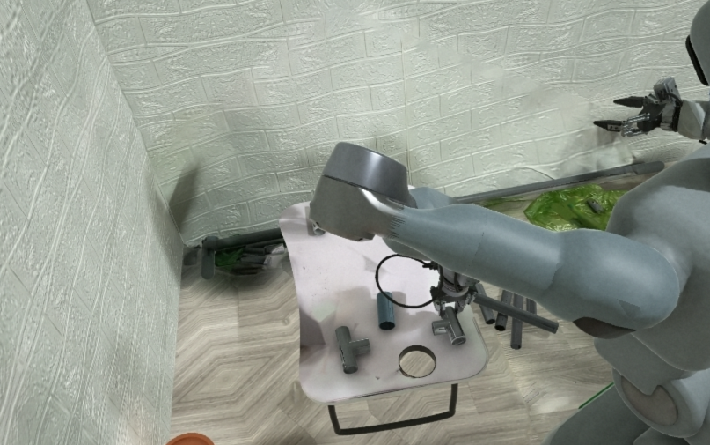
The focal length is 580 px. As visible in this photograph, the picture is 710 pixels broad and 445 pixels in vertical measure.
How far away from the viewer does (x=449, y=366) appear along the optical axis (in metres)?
1.211

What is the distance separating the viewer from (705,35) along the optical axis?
25.33 inches

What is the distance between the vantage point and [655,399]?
0.934 meters

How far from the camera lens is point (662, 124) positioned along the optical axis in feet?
3.995

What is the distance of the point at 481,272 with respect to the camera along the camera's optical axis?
0.704 meters

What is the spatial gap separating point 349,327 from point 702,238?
758 mm

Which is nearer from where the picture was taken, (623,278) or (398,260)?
(623,278)

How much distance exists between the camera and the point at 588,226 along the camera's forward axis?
1797mm

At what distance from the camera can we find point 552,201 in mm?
1883

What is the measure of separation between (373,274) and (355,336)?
0.588 feet

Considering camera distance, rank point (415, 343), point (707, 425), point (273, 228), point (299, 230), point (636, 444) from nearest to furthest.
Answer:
point (707, 425)
point (636, 444)
point (415, 343)
point (299, 230)
point (273, 228)

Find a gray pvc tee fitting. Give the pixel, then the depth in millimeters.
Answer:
[361,344], 1225 millimeters

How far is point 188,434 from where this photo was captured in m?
1.210

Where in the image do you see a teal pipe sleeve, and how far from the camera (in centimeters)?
(384, 310), 127.5 centimeters

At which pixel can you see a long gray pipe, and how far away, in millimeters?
[500,306], 1556 millimeters

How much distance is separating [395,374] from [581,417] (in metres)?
0.360

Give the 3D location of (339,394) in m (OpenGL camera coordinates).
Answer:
(-0.033, -0.352, -1.180)

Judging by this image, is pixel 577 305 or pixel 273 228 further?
pixel 273 228

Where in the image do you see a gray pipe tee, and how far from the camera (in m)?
(445,327), 1.229 m

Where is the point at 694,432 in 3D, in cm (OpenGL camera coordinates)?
(51.8, -32.0, -90.7)

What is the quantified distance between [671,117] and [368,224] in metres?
0.836
